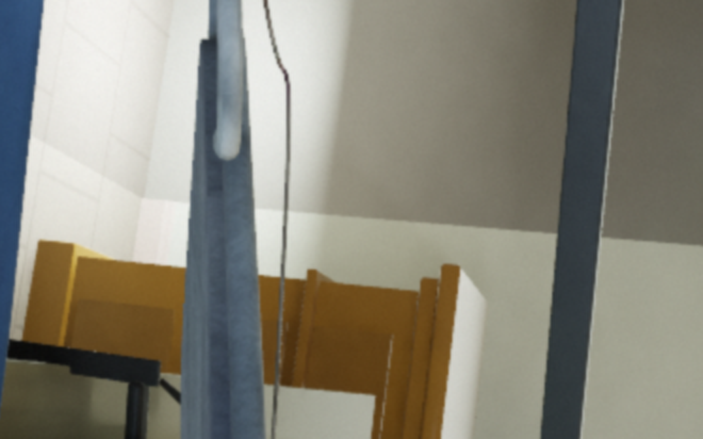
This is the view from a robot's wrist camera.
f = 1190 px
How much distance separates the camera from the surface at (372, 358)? Roughly 218.4 centimeters.
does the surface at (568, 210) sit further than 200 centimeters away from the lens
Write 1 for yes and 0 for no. 0
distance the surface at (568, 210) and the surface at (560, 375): Roughly 11.0 centimeters.
